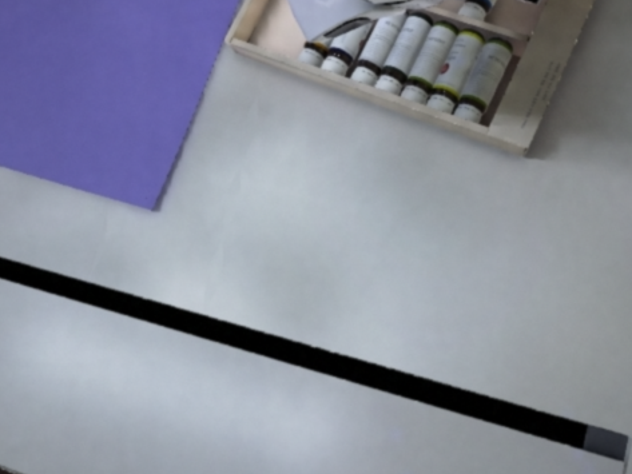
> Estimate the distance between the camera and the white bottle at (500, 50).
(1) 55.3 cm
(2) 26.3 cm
1
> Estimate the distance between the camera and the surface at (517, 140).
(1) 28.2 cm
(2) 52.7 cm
2
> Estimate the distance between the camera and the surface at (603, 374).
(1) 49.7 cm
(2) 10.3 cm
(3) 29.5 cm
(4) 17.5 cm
1
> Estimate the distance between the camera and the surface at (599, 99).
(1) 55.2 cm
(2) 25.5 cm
1
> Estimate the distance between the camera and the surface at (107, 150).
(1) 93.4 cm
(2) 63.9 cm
2
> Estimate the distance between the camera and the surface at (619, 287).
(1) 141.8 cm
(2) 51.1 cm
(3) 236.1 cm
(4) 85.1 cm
2
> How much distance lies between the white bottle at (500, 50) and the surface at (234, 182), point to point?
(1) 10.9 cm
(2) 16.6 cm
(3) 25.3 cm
3
